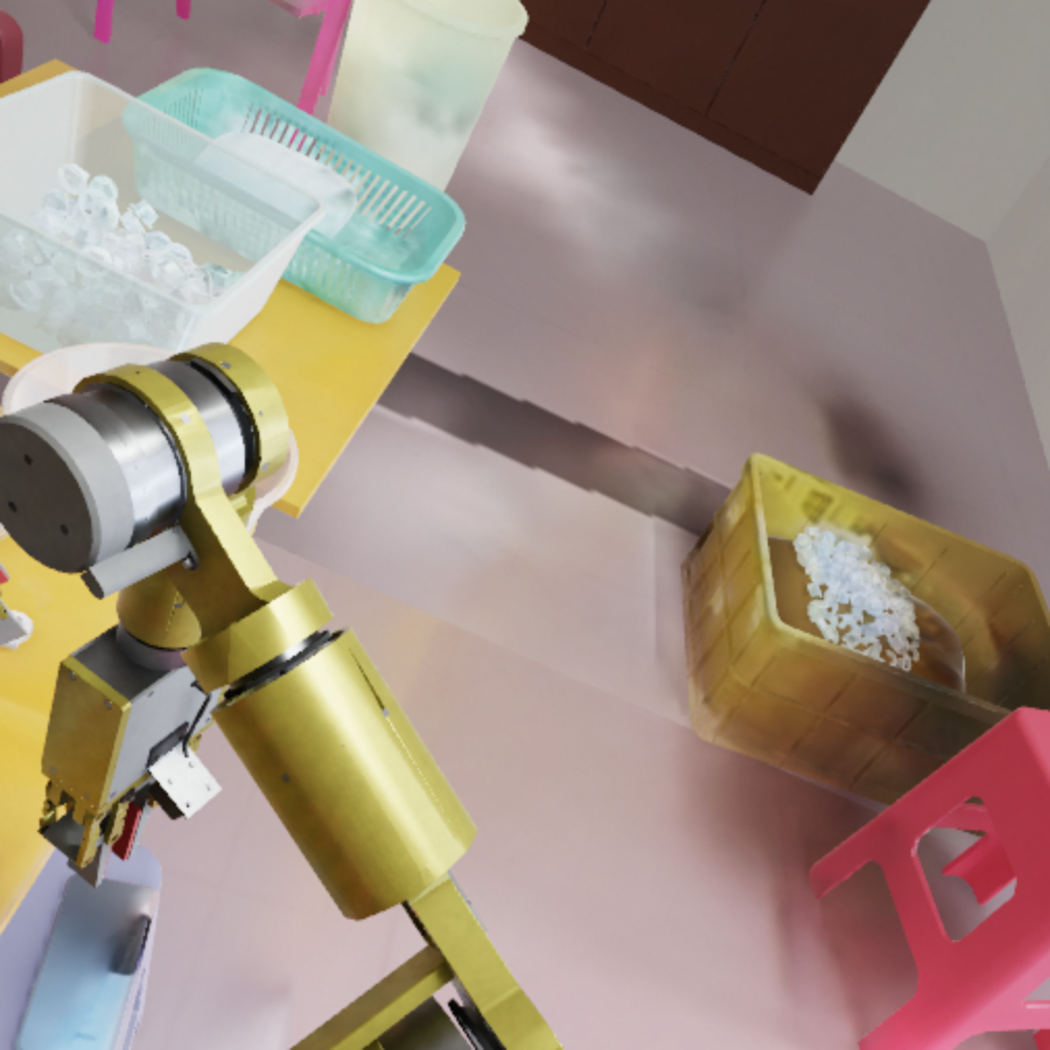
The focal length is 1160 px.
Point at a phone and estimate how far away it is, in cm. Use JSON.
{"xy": [84, 980], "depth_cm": 91.9}
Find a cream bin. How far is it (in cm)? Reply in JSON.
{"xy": [405, 79], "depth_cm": 238.4}
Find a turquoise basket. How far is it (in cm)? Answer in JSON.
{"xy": [389, 262], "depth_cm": 154.2}
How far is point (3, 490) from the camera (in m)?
0.434
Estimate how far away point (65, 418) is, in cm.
41.7
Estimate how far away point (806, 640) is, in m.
1.760
